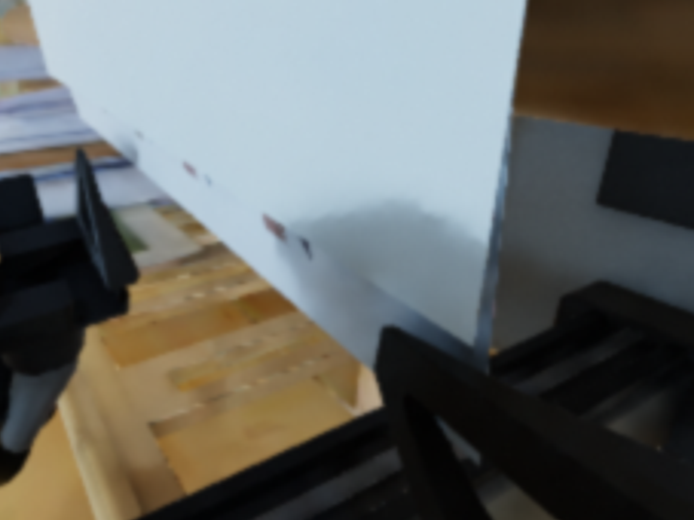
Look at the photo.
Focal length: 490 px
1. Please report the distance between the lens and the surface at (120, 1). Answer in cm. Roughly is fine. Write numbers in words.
Fourteen centimetres
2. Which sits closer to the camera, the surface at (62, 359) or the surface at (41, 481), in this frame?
The surface at (62, 359)
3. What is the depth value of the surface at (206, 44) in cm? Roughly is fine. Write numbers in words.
Eleven centimetres
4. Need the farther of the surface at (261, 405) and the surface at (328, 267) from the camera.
The surface at (261, 405)
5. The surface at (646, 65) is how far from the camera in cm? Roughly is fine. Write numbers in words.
Fifteen centimetres
